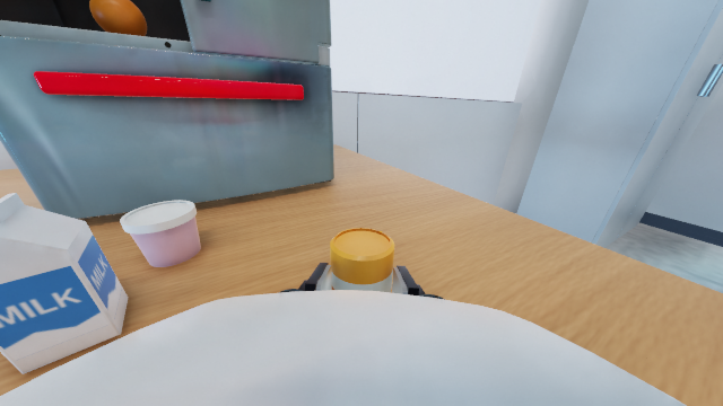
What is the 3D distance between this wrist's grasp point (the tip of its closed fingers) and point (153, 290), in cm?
18.8

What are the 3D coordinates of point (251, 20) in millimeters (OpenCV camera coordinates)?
(-137, -228, 281)

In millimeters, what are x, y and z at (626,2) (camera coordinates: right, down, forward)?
(1251, -947, 1065)

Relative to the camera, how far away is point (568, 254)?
9.98 inches

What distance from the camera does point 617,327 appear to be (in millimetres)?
171

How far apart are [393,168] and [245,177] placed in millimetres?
342

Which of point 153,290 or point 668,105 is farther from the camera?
point 668,105

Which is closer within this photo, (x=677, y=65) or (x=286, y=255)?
(x=286, y=255)

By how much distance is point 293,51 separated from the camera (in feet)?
1.041

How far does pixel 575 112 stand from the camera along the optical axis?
50.82 inches

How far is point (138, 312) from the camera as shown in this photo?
0.572ft

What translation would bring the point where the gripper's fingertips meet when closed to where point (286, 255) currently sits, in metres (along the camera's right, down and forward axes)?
(-0.081, 0.002, 0.096)

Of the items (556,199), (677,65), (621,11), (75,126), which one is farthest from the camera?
(556,199)

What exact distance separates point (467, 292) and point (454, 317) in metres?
0.169

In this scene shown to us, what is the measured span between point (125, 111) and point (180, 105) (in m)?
0.052

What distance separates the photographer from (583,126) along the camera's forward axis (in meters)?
1.273

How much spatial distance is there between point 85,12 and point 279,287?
1.746 feet

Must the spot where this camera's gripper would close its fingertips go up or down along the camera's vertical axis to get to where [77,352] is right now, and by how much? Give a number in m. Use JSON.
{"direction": "down", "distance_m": 0.043}

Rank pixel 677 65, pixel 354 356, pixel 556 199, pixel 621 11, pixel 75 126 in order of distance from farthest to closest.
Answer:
pixel 556 199 → pixel 621 11 → pixel 677 65 → pixel 75 126 → pixel 354 356

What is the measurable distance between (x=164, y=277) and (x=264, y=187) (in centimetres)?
18.5

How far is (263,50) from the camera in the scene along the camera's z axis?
29.9cm

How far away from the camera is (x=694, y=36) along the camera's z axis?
0.931 meters

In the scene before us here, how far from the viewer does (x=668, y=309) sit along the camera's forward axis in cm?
18.7

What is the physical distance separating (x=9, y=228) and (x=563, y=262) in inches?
16.60

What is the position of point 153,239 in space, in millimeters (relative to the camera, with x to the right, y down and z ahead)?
(-189, 33, 205)

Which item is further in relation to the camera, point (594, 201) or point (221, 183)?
point (594, 201)

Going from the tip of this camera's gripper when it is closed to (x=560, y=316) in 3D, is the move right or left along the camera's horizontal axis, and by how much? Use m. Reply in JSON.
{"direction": "right", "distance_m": 0.158}
